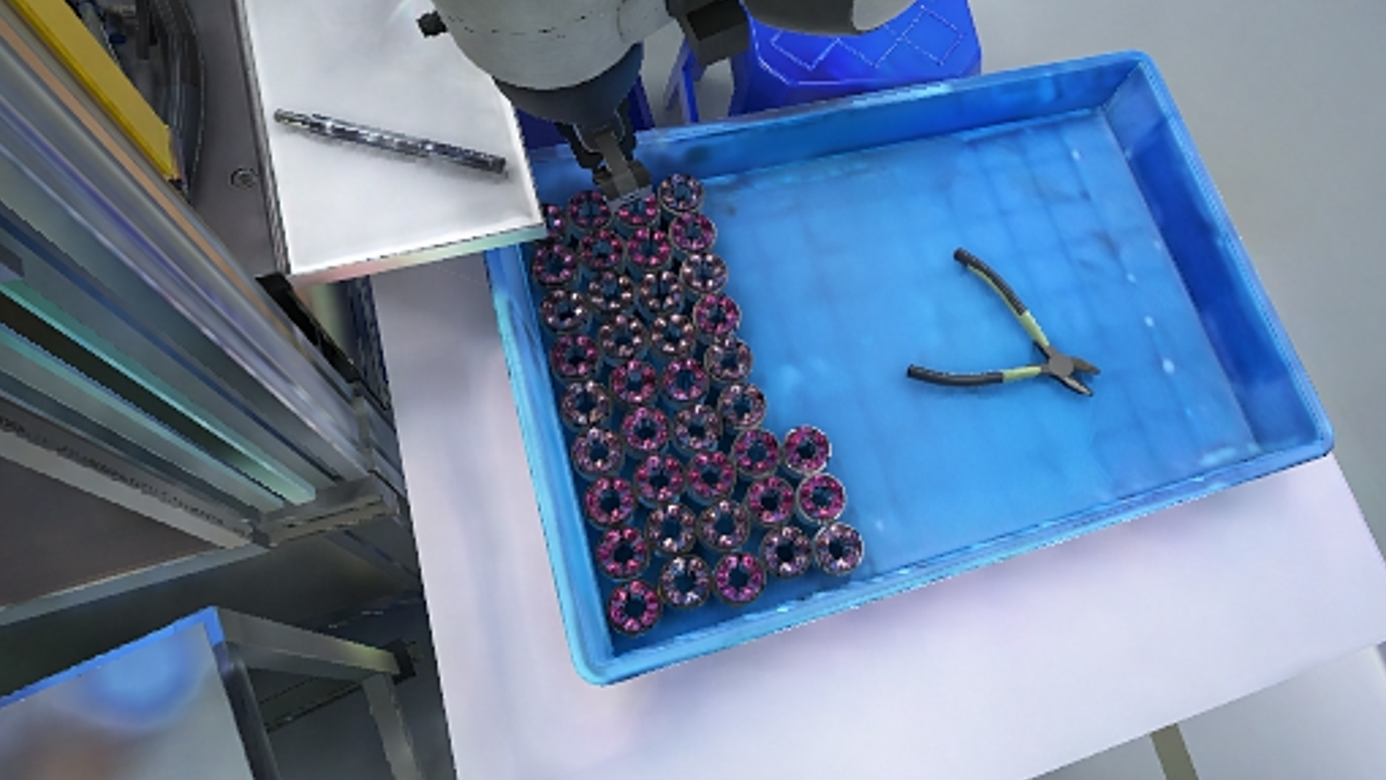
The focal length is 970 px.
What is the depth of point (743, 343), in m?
0.712
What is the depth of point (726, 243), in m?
0.767
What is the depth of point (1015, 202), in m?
0.829
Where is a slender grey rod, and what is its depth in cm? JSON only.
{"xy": [403, 145], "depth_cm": 60.7}
